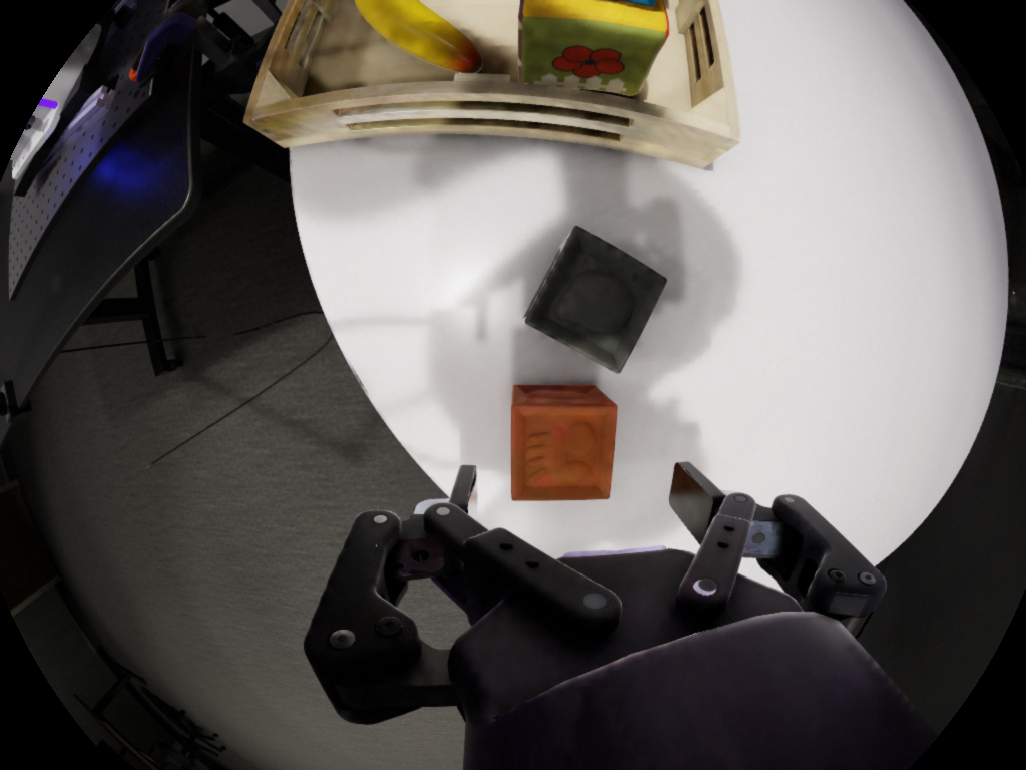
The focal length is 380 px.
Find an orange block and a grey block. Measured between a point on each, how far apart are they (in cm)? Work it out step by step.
Orange block: pixel (548, 446), depth ≈ 19.3 cm
Grey block: pixel (574, 310), depth ≈ 17.7 cm
Offset across the image ≈ 6.8 cm
Depth offset = 19.3 - 17.7 = 1.6 cm
Total distance = √(offset across the image² + depth offset²) = √(6.8² + 1.6²) = 7.0 cm
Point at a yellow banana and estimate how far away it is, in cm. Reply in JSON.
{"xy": [408, 30], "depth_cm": 16.0}
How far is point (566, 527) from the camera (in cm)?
26.0
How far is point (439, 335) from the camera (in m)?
0.23
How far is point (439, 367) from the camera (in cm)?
23.8
